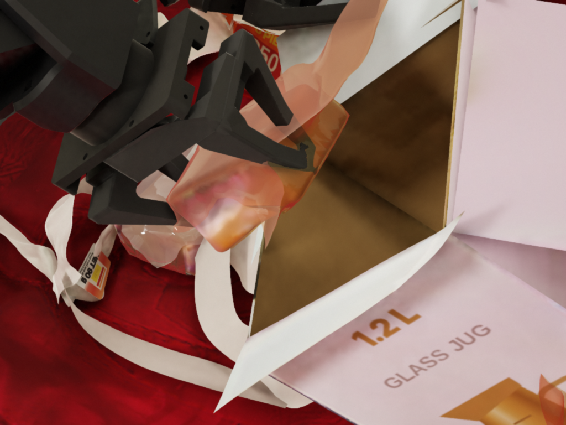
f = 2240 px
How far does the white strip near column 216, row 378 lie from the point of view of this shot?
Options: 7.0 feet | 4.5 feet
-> 4.5 feet
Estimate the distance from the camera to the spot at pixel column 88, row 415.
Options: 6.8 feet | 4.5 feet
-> 4.5 feet
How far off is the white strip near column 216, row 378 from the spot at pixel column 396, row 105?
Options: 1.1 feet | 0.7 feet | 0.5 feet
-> 0.7 feet
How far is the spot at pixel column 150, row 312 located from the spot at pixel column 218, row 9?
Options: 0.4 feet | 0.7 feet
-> 0.7 feet
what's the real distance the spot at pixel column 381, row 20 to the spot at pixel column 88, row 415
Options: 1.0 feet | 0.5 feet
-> 1.0 feet
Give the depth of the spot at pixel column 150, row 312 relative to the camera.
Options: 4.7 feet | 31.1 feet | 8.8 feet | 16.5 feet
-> 4.7 feet
